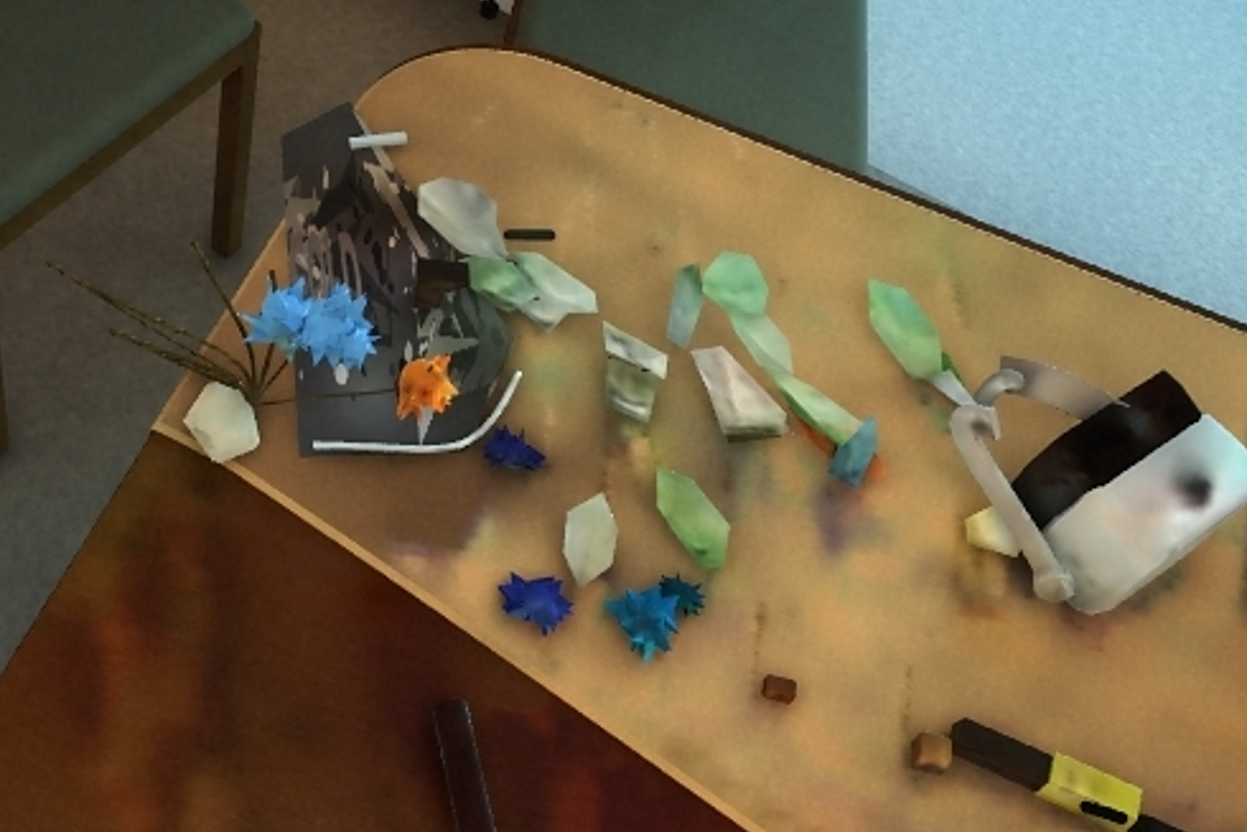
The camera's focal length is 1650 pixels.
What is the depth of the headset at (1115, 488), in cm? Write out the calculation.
Physical size ≈ 17.5 cm
Edges: (1011, 356), (1175, 564)
Size in pixels = √((1175 - 1011)² + (564 - 356)²) = 265 px
Distance = focal length · physical size / size in pixels = 1650 · 17.5 / 265 = 109.0 cm
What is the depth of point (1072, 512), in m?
1.124
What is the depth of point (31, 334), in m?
2.077
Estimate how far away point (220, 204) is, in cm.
212.5
